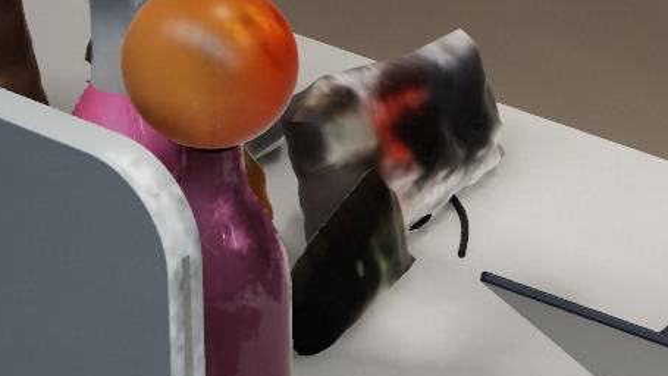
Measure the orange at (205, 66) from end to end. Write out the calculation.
True size: about 8.2 cm
Opposite edges: (148, 124), (271, 1)
Apparent size = sqrt((271 - 148)^2 + (124 - 1)^2) = 174 px
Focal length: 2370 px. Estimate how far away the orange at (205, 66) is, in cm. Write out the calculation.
Distance = focal length * true size / apparent size = 2370 * 8.2 / 174 = 111.7 cm
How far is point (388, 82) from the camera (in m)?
1.442
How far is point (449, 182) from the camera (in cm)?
149.5
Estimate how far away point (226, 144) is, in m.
1.134
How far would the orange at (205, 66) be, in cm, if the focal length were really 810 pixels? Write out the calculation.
Distance = focal length * true size / apparent size = 810 * 8.2 / 174 = 38.2 cm
